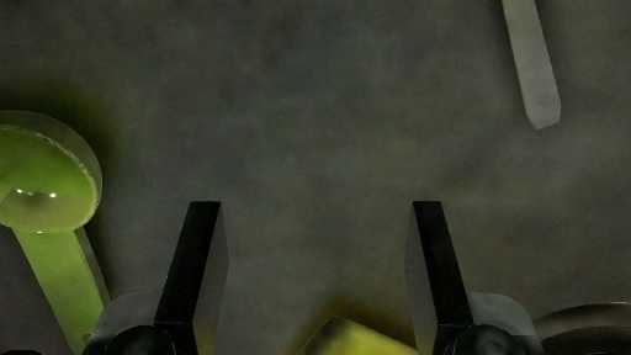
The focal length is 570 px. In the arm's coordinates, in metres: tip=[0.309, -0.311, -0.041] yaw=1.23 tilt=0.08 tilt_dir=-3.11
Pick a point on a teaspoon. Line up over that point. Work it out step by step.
Teaspoon: at (541, 80)
Where the gripper would land: (318, 150)
Error right in the picture ≈ 0.062 m
Error up in the picture ≈ 0.026 m
Picture right, in the arm's axes = (cos(yaw), sin(yaw)) = (cos(1.23), sin(1.23)) = (0.334, 0.942)
Picture up, in the arm's axes = (-sin(yaw), cos(yaw)) = (-0.942, 0.334)
Move = error right * picture right + error up * picture up = 0.062 * (0.334, 0.942) + 0.026 * (-0.942, 0.334) = (-0.004, 0.067) m
Goal = tip + move = (0.309, -0.311) + (-0.004, 0.067) = (0.305, -0.244) m
Distance to move = sqrt((-0.004)^2 + 0.067^2) = 0.067 m
Lined up already (within 0.02 m)? 0.067 >= 0.02, so no
